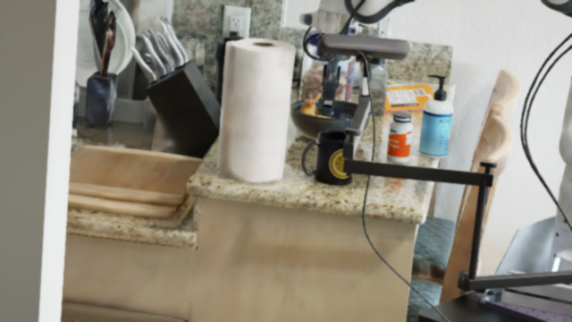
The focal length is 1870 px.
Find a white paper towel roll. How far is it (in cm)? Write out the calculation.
Pixel: (255, 97)
Opposite edges: (248, 182), (261, 38)
Size in pixels = sqrt((261 - 248)**2 + (182 - 38)**2) = 145 px
Physical size ~ 30.4 cm
Distance = focal length * physical size / size in pixels = 1870 * 30.4 / 145 = 392.1 cm
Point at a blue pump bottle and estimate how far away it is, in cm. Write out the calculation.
Pixel: (440, 110)
Opposite edges: (432, 158), (439, 101)
Size in pixels = sqrt((439 - 432)**2 + (158 - 101)**2) = 57 px
Physical size ~ 13.1 cm
Distance = focal length * physical size / size in pixels = 1870 * 13.1 / 57 = 429.8 cm
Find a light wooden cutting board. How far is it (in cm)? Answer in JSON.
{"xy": [151, 209], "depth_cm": 400.6}
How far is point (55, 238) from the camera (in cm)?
265.1
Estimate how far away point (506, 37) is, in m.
4.942
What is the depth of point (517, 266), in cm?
393.6
